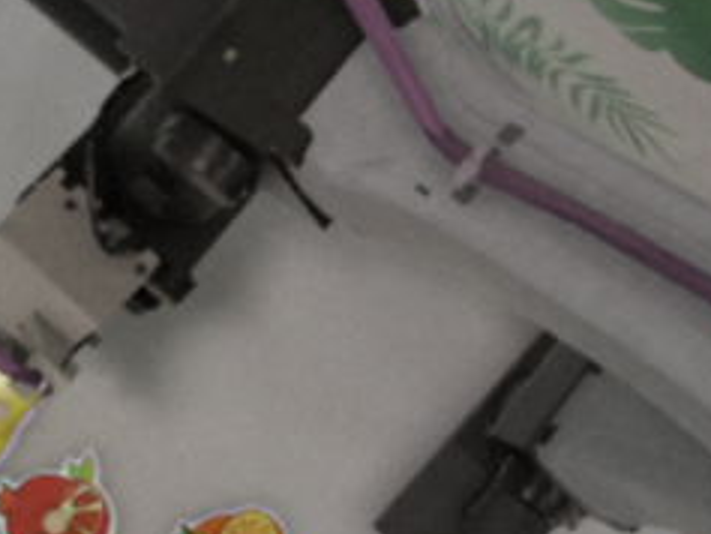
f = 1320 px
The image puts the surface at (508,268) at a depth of 37 cm.
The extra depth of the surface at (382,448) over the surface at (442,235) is 37 cm.
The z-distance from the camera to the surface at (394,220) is 39 cm.
